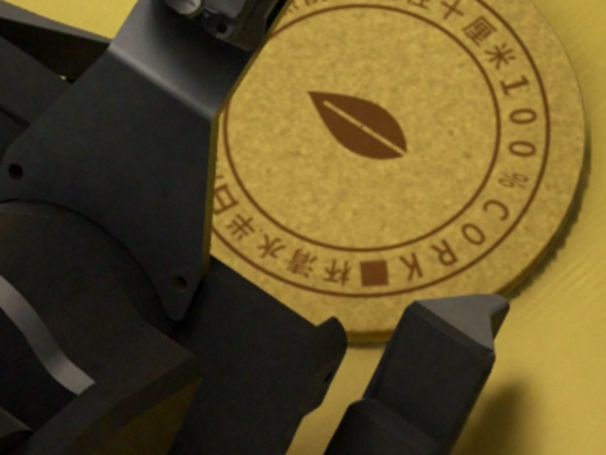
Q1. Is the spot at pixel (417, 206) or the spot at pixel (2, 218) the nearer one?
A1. the spot at pixel (2, 218)

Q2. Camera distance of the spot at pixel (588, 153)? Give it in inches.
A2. roughly 36.0 in

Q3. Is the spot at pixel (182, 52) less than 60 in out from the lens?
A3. yes

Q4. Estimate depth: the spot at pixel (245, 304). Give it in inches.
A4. roughly 30.6 in

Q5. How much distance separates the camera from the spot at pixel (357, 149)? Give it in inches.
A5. roughly 35.7 in

